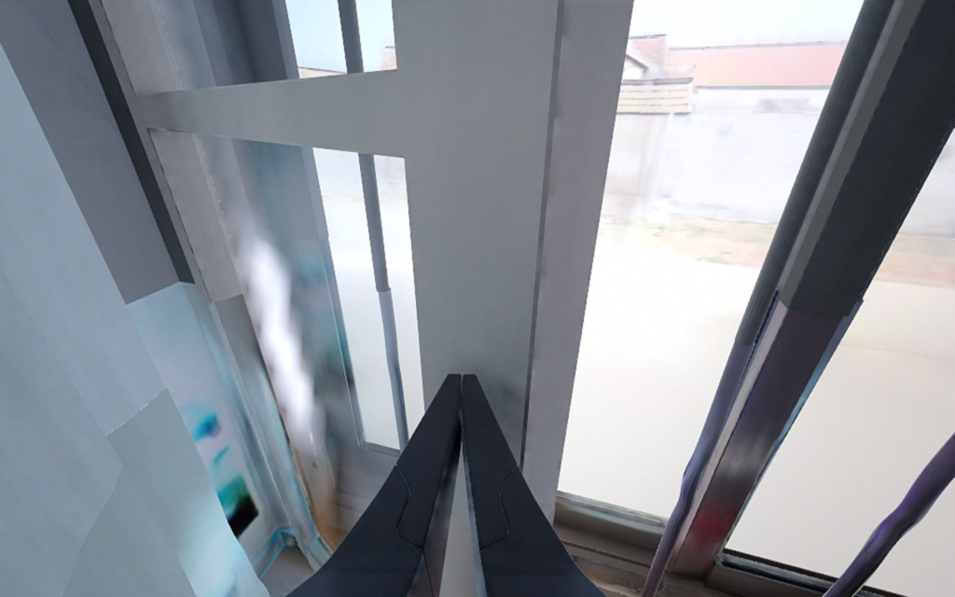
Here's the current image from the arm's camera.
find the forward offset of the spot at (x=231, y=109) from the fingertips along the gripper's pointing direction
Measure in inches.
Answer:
~4.4 in.
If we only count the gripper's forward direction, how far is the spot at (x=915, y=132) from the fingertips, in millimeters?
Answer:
~210 mm.
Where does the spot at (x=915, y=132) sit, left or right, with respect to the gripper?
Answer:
Right.
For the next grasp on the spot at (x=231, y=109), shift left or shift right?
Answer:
Left.
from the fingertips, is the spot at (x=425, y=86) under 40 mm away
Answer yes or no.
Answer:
No.
